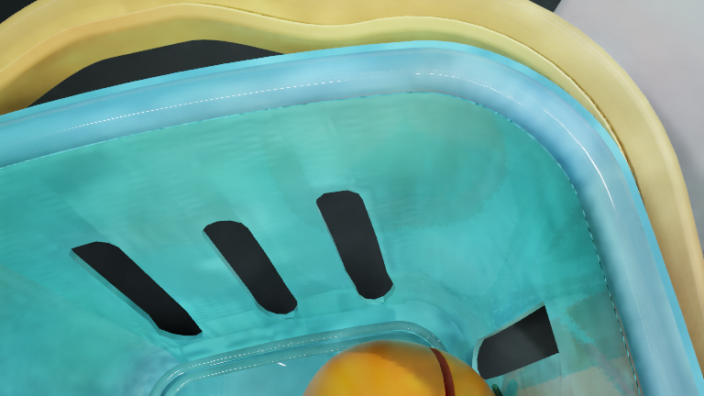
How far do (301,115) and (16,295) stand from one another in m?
0.098

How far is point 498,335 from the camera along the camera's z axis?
26.5 cm

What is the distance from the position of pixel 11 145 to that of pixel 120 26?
0.031 m

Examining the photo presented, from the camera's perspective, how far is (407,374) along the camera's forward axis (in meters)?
0.210

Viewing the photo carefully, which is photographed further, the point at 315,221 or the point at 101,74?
the point at 101,74

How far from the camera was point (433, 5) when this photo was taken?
6.19 inches

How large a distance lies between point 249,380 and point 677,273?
6.34 inches

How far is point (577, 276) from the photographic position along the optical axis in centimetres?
15.5

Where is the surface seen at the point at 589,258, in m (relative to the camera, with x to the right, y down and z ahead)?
(0.042, 0.011, 0.146)

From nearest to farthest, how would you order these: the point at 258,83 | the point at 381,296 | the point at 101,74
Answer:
the point at 258,83, the point at 381,296, the point at 101,74

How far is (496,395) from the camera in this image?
0.226 meters

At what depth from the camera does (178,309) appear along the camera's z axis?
28.0 centimetres

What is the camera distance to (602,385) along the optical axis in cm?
15.3

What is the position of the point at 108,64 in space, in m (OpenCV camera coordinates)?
(-0.090, -0.050, 0.307)

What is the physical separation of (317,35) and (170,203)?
0.056 m

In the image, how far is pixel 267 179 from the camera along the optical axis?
184 millimetres

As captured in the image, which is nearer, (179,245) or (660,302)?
(660,302)

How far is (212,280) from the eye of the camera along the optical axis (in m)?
0.231

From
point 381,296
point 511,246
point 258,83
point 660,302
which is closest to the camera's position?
point 660,302

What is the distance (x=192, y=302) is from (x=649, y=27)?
14.4 cm

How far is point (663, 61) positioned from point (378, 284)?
12.1 cm

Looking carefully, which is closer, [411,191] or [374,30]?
[374,30]

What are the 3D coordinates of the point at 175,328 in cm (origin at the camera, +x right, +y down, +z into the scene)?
(-5.9, 4.4, 27.9)
